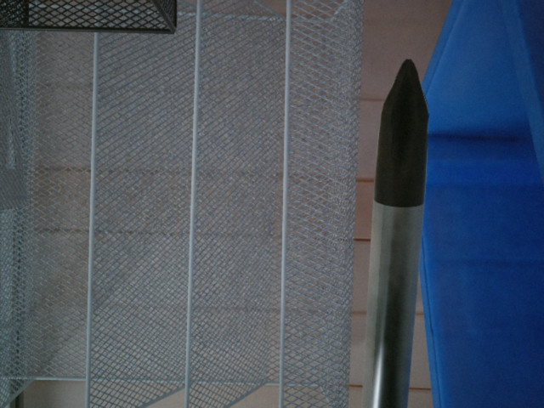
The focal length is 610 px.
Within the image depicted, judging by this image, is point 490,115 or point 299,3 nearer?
point 490,115

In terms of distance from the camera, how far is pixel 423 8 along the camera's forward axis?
1.798 feet

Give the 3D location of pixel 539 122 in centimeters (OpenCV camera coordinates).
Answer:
(7.8, -2.4, 18.0)

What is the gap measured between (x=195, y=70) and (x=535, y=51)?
0.838 feet

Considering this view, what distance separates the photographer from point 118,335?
432 mm

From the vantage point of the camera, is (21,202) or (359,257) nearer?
(21,202)

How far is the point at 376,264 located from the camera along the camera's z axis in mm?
60

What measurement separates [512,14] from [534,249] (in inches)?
5.84

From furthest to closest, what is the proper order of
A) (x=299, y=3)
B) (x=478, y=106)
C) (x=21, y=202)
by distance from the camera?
(x=299, y=3), (x=21, y=202), (x=478, y=106)

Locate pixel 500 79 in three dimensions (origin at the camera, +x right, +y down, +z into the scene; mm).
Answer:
(111, -61, 299)

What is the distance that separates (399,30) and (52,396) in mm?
460

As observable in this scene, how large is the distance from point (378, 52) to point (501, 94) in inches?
10.08

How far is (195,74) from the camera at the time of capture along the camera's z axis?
404mm

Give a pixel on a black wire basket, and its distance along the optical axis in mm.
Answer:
(164, 30), 388 mm

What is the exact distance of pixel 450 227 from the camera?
31.6 cm

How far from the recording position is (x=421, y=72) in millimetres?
553

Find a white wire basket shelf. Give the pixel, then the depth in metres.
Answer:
[316,21], 0.521 metres

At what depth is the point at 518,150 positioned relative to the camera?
338mm

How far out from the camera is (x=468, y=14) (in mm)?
263
